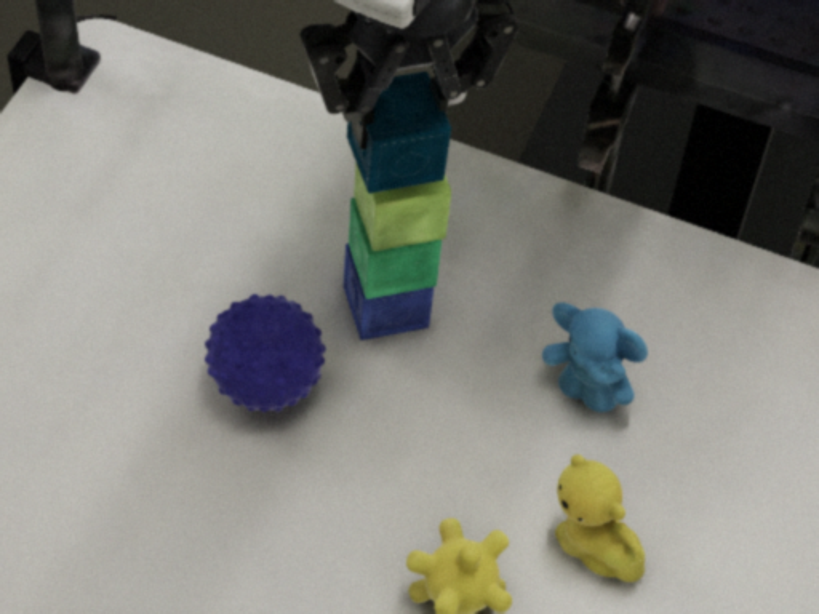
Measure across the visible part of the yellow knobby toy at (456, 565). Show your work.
Physical span ~ 6.0 cm
Opposite edges: (408, 568), (497, 564)
Span in pixels = sqrt((497 - 408)**2 + (568 - 564)**2) = 89 px
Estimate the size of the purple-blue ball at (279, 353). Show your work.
Physical span ~ 8.2 cm
Opposite edges: (207, 353), (324, 353)
Span in pixels = 324 - 207 = 117 px
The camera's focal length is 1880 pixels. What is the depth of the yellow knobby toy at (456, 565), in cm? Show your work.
Distance from the camera = focal length * physical span / span in pixels = 1880 * 6.0 / 89 = 126.7 cm
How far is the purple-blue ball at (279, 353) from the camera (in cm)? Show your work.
Distance from the camera = focal length * physical span / span in pixels = 1880 * 8.2 / 117 = 131.8 cm
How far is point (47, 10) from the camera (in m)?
1.47
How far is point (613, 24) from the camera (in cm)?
148.0
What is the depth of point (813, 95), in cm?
144.7
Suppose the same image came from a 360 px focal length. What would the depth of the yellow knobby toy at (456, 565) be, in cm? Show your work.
Distance from the camera = focal length * physical span / span in pixels = 360 * 6.0 / 89 = 24.3 cm
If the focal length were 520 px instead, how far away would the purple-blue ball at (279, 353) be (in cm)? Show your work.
Distance from the camera = focal length * physical span / span in pixels = 520 * 8.2 / 117 = 36.4 cm
